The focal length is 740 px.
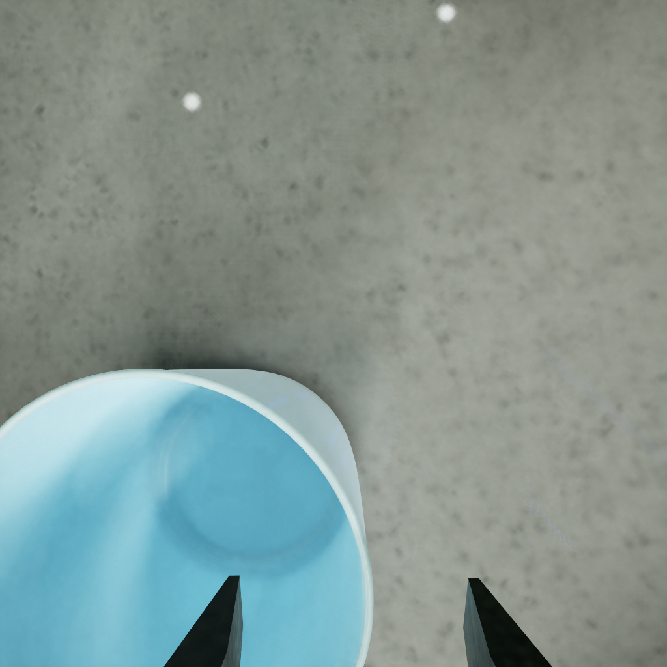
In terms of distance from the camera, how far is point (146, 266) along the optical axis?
0.21m

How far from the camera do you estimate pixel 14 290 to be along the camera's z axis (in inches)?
8.63

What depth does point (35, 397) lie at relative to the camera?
22.1 cm

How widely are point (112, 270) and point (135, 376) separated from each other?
9.6 cm

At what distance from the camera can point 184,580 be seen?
7.88 inches

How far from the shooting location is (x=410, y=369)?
207 millimetres

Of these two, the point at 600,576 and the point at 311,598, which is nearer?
the point at 311,598

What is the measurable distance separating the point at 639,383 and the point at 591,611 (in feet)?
0.21

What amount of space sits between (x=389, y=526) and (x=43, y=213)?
135 mm

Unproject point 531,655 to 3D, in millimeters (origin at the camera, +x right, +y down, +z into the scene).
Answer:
(24, 39, 90)

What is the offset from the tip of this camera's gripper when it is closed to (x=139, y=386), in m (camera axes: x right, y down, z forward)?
(-0.045, -0.029, 0.054)

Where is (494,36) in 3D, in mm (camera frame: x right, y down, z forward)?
(43, -79, 199)

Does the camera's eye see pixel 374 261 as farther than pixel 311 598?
Yes

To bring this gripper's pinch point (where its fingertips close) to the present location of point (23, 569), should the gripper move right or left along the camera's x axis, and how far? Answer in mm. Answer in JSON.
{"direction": "left", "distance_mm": 68}

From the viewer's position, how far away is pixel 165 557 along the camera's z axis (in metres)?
0.20

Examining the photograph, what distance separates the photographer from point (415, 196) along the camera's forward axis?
204 mm

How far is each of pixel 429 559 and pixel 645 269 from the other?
0.326 ft

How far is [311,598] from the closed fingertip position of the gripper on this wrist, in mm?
81

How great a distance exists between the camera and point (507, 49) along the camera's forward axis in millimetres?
198

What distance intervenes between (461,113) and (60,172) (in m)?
0.12

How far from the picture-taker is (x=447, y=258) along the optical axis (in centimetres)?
20.4

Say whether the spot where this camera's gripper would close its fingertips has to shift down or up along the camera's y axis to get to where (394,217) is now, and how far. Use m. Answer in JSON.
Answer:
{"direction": "up", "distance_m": 0.072}

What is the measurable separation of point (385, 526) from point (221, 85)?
0.436 feet

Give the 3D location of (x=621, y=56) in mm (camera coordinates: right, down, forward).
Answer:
(76, -73, 195)
